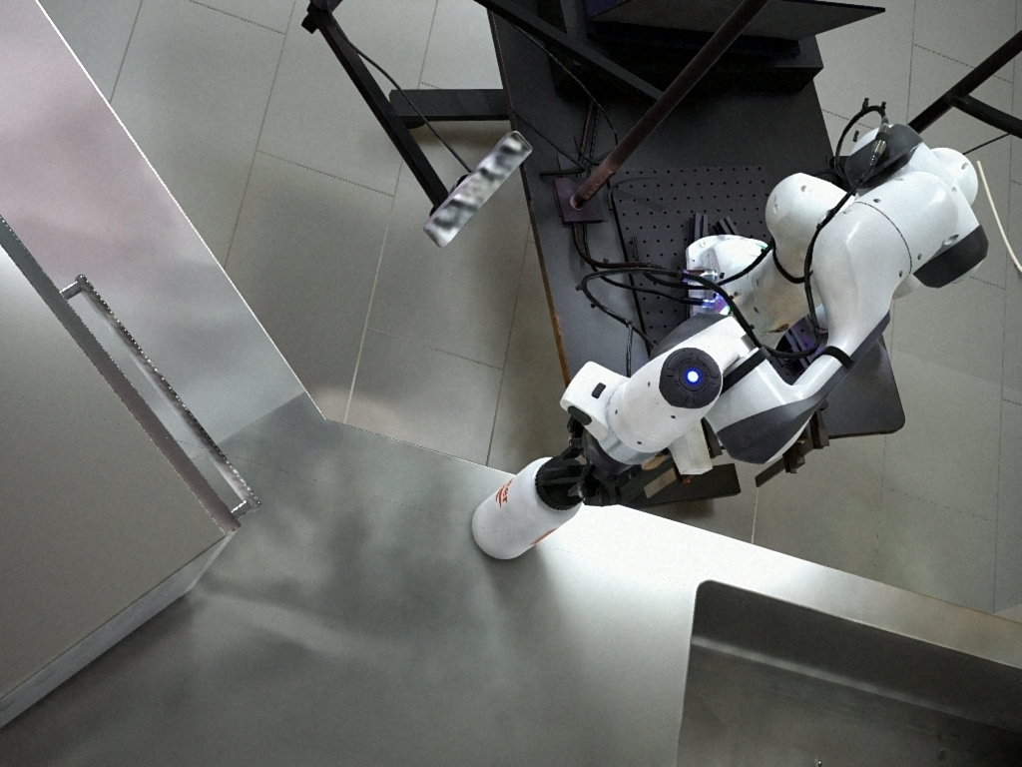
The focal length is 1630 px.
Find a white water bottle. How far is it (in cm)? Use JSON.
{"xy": [524, 522], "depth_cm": 215.5}
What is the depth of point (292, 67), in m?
3.418
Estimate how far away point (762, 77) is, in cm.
284.7
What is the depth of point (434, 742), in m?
2.176
